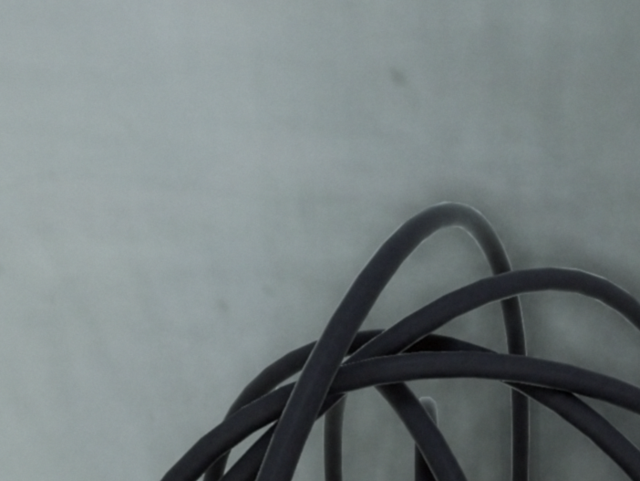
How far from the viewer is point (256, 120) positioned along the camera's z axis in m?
0.121

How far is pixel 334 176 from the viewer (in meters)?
0.119

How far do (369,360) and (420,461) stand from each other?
10 mm

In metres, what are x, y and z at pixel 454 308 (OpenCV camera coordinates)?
(0.009, 0.005, 0.078)

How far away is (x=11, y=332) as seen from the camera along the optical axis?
16.2 cm

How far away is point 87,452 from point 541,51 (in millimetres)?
98

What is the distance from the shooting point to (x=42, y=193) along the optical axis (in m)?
0.145

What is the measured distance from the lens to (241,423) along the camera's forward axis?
75mm

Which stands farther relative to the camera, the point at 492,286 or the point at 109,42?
the point at 109,42

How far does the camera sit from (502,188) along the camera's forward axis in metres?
0.109

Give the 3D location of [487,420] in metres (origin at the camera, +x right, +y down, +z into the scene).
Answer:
(0.019, 0.020, 0.124)

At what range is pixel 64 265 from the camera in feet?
0.489

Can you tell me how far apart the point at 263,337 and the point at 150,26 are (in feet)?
0.129

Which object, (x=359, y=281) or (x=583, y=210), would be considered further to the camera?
(x=583, y=210)

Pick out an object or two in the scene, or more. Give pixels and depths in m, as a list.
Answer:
- whisk (535,378): 0.075 m

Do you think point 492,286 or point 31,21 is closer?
point 492,286

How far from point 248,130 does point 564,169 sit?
0.036 metres

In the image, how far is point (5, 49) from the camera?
0.136m
